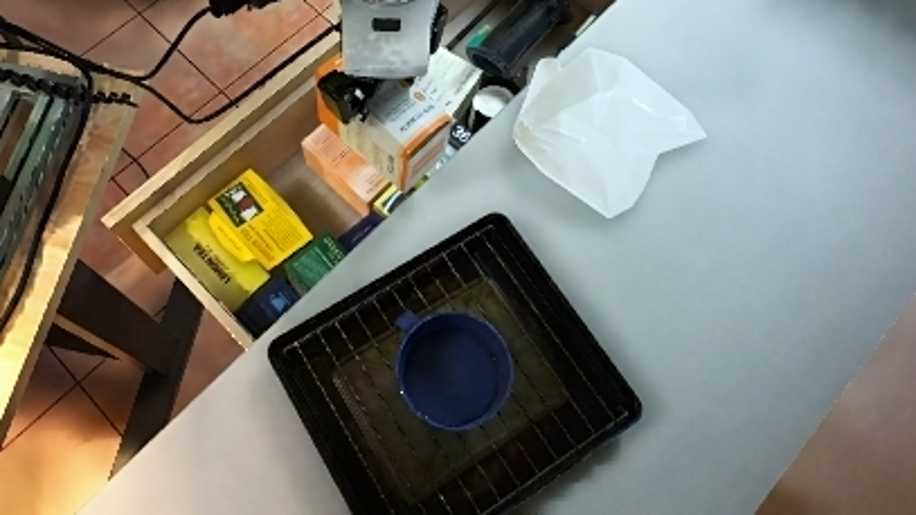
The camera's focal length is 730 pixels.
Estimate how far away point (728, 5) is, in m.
0.929
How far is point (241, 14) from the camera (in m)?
2.052
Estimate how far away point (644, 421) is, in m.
0.726
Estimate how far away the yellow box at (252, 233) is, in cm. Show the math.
Actual size ≈ 9.4 cm
Edges: (233, 253), (284, 202)
Size in the image = √((284 − 233)² + (253 − 202)²) = 72 px
Distance = focal length × actual size / size in the image = 730 × 9.4 / 72 = 95.3 cm
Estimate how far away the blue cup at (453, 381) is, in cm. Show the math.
Actual size ≈ 11.3 cm
Edges: (453, 310), (453, 428)
Size in the image = 428 − 310 = 118 px
Distance = focal length × actual size / size in the image = 730 × 11.3 / 118 = 69.9 cm
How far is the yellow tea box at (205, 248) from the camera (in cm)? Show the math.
Actual size ≈ 13.8 cm
Edges: (180, 222), (251, 296)
Size in the image = √((251 − 180)² + (296 − 222)²) = 103 px
Distance = focal length × actual size / size in the image = 730 × 13.8 / 103 = 97.8 cm
